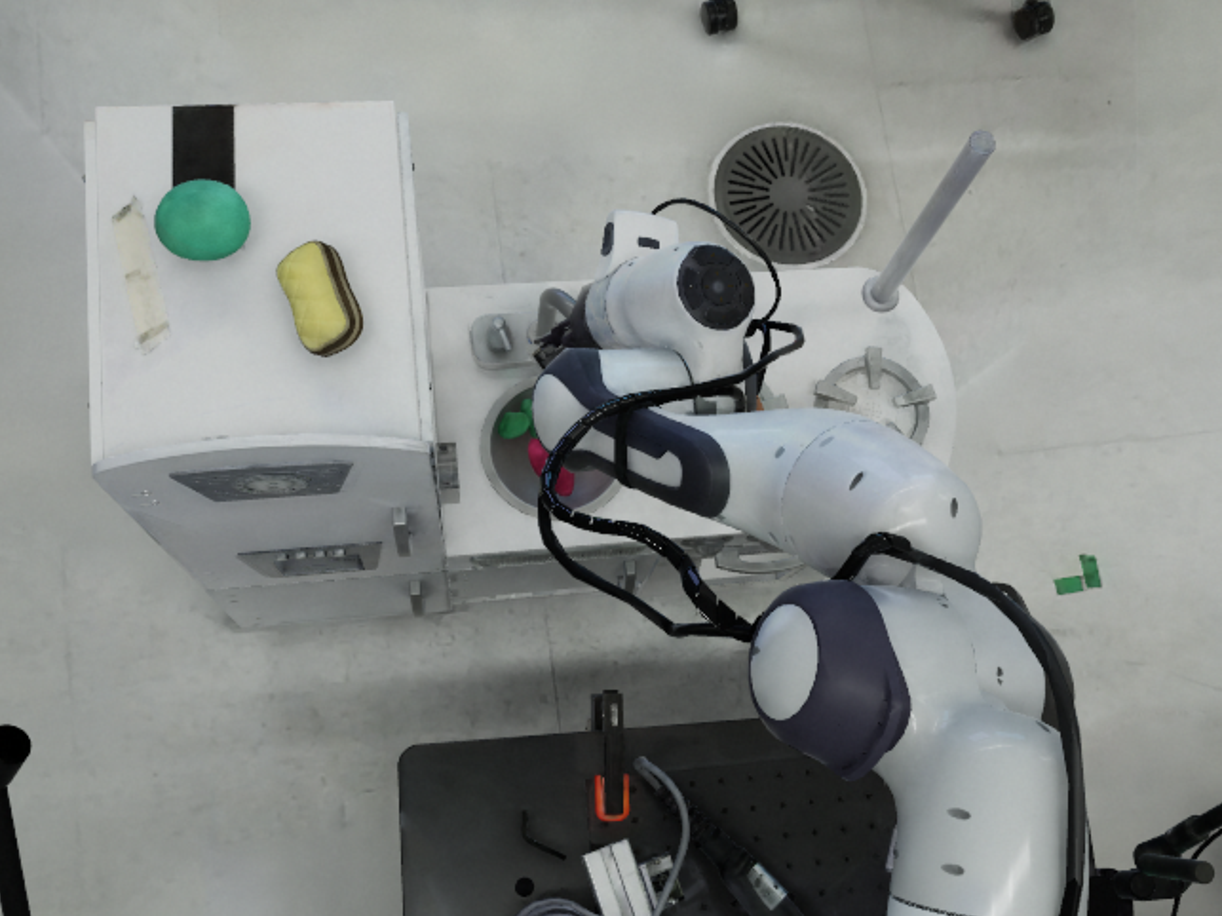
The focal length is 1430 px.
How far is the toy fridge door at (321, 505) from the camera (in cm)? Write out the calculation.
Real span ≈ 25.6 cm
Opposite edges: (134, 520), (436, 496)
Span in the image = sqrt((436 - 134)^2 + (520 - 496)^2) = 303 px
Depth = focal length * real span / span in the image = 1430 * 25.6 / 303 = 120.8 cm
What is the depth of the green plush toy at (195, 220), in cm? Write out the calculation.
Real span ≈ 7.0 cm
Opposite edges: (154, 220), (250, 220)
Span in the image = 250 - 154 = 96 px
Depth = focal length * real span / span in the image = 1430 * 7.0 / 96 = 104.3 cm
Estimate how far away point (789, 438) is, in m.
0.973
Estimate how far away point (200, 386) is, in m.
1.119
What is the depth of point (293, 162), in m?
1.176
